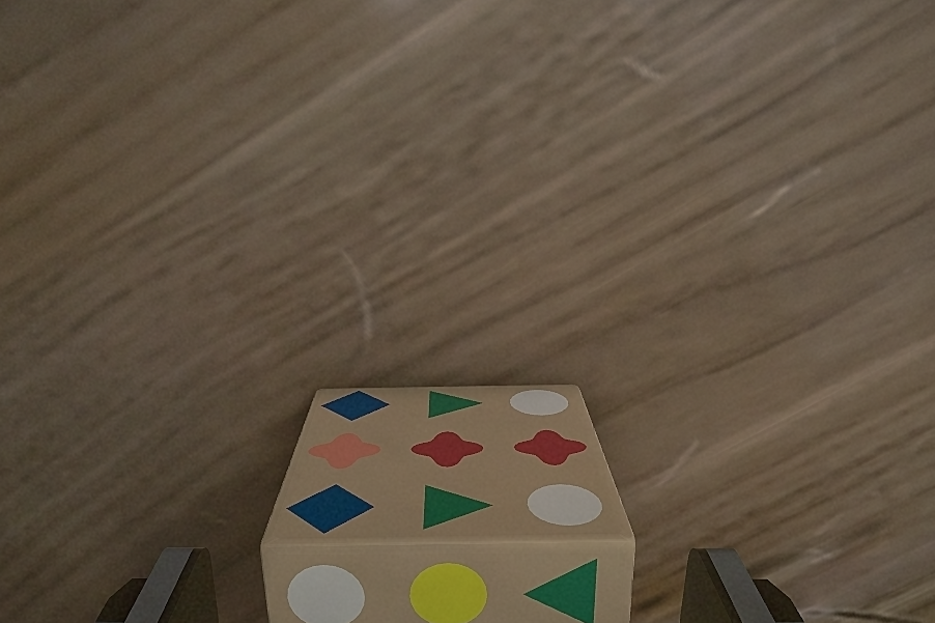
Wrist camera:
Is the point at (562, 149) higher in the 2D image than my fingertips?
Yes

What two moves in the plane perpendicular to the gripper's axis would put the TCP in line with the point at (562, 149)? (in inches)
Right 0.9 in and up 2.9 in

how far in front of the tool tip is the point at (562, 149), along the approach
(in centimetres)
3.2 cm

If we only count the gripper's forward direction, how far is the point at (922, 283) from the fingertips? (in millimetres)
31 mm

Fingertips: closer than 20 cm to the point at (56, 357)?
Yes

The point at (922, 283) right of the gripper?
Yes

